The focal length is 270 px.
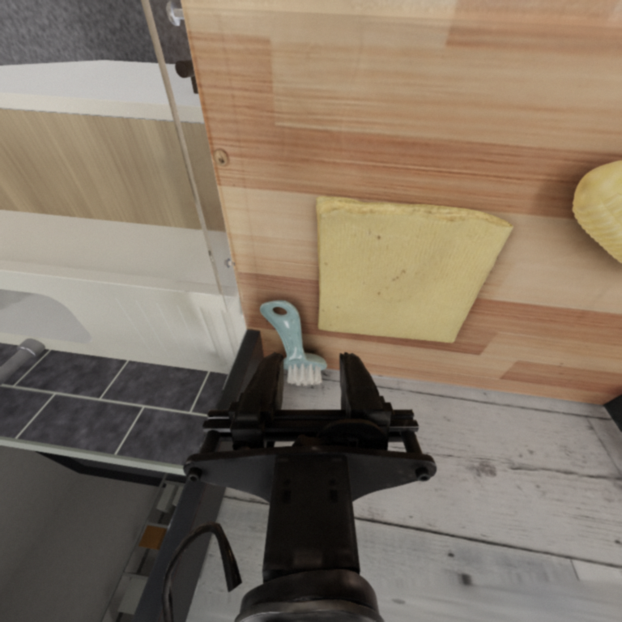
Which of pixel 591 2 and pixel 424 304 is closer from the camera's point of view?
pixel 591 2

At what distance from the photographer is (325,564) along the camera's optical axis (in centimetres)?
7.5

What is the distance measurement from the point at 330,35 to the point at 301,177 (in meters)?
0.056

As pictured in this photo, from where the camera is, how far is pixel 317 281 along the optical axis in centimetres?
19.5

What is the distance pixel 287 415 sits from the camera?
0.131 meters

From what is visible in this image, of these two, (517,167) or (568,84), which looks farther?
(517,167)

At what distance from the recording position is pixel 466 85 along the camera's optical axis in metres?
0.112

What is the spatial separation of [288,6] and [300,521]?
0.604 feet

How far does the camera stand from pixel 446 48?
10.5 centimetres

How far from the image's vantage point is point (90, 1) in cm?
53.7

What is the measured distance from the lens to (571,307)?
18.2 cm

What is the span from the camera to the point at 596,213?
0.382 ft

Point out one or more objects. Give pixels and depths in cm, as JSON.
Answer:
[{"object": "light blue brush", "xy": [292, 340], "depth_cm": 23.3}, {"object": "folded yellow cloth", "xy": [418, 256], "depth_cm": 16.2}]

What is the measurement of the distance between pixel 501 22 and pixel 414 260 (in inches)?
3.95

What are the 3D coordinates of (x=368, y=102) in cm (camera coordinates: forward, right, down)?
(12.0, 2.6, -9.3)

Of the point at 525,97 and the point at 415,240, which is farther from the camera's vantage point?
the point at 415,240

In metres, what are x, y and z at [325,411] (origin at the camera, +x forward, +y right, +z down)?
(0.131, 0.007, 0.049)

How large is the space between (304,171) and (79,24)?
827mm
